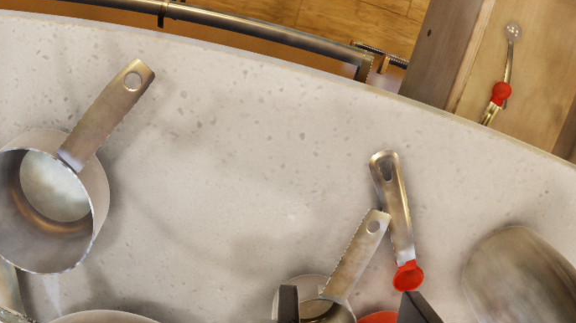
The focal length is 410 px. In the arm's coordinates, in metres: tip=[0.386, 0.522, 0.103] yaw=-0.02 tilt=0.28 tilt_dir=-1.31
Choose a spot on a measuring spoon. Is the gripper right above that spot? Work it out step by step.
Measuring spoon: pixel (402, 223)
Going straight down, the gripper lands at: (311, 188)
Error right in the picture: about 0.062 m
Error up in the picture: about -0.017 m
Picture right, in the arm's axes = (cos(yaw), sin(yaw)) = (cos(-0.02), sin(-0.02)) = (1.000, -0.020)
Picture up, in the arm's axes = (-sin(yaw), cos(yaw)) = (0.020, 1.000)
Move = error right * picture right + error up * picture up = 0.062 * (1.000, -0.020) + (-0.017) * (0.020, 1.000) = (0.062, -0.018) m
Goal = tip + move = (0.386, 0.522) + (0.062, -0.018) = (0.448, 0.504) m
Length of the move = sqrt(0.062^2 + (-0.018)^2) = 0.065 m
Lined up (within 0.02 m)? 0.065 >= 0.02, so no
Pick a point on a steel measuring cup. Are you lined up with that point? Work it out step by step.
Steel measuring cup: pixel (36, 185)
Going straight down, the gripper lands at: (311, 188)
Error right in the picture: about -0.187 m
Error up in the picture: about -0.002 m
Picture right, in the arm's axes = (cos(yaw), sin(yaw)) = (cos(-0.02), sin(-0.02)) = (1.000, -0.020)
Picture up, in the arm's axes = (-sin(yaw), cos(yaw)) = (0.020, 1.000)
Move = error right * picture right + error up * picture up = -0.187 * (1.000, -0.020) + (-0.002) * (0.020, 1.000) = (-0.187, 0.002) m
Goal = tip + move = (0.386, 0.522) + (-0.187, 0.002) = (0.199, 0.524) m
Length of the move = sqrt((-0.187)^2 + 0.002^2) = 0.187 m
Lined up (within 0.02 m)? 0.187 >= 0.02, so no
